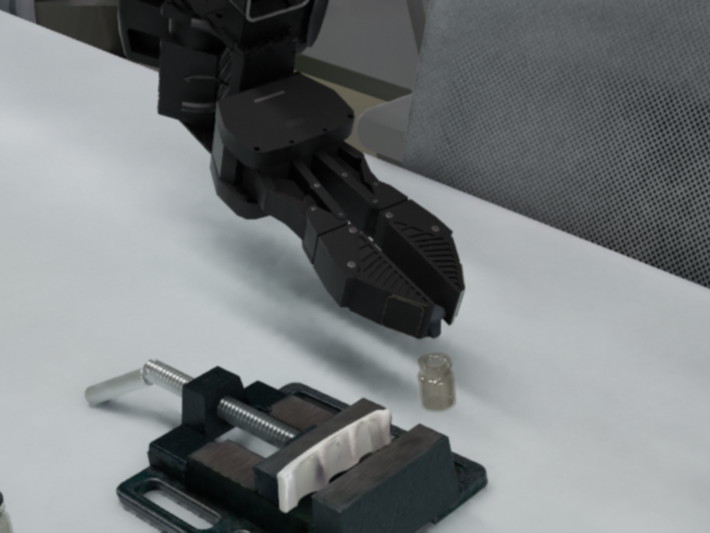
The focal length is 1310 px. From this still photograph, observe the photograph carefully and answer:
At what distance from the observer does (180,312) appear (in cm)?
88.7

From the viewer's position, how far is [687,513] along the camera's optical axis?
0.650m

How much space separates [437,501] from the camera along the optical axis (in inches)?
25.72

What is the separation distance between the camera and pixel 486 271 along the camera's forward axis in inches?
35.54

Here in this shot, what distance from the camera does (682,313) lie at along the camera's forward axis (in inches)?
32.60

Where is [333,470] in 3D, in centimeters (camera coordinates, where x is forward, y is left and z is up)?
(65.7, 1.1, -10.2)

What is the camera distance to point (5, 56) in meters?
1.473

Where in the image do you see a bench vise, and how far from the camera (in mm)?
(349,478), 625 mm

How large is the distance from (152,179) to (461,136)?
26.5cm

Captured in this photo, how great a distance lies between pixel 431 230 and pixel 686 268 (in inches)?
9.37

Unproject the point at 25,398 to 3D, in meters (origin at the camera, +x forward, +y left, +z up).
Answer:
(0.804, 0.202, -0.081)

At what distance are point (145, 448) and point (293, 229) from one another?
0.497 feet

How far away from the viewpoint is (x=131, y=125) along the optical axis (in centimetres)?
123.3

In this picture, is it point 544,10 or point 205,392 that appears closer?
point 205,392

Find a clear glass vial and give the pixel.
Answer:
(432,398)

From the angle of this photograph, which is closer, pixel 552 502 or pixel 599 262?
pixel 552 502

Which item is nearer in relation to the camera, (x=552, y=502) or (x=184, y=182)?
(x=552, y=502)

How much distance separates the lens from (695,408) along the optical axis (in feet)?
2.400

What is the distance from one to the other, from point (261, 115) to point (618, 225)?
30.7 centimetres
